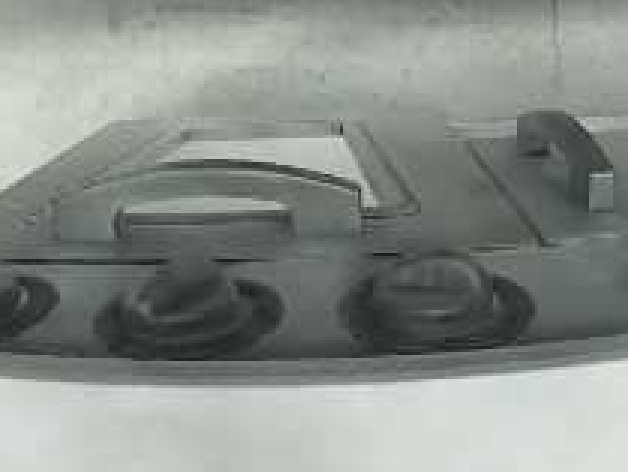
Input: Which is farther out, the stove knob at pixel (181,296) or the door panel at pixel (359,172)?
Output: the door panel
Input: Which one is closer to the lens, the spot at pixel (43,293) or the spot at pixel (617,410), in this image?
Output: the spot at pixel (617,410)
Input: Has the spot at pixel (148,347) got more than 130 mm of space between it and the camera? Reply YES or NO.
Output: YES
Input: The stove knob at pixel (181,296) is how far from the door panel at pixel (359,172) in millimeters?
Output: ~197 mm
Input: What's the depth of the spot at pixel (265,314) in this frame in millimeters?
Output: ~208 mm
